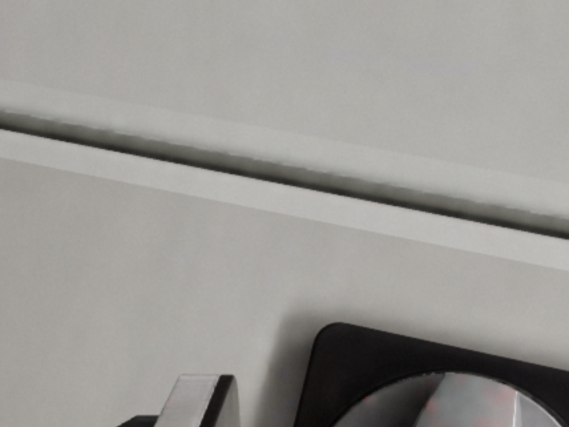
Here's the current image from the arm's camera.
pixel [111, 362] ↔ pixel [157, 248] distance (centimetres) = 3.3
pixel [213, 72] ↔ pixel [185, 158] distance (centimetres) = 3.0
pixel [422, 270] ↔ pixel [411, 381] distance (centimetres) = 3.0
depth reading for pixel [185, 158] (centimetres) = 33.5
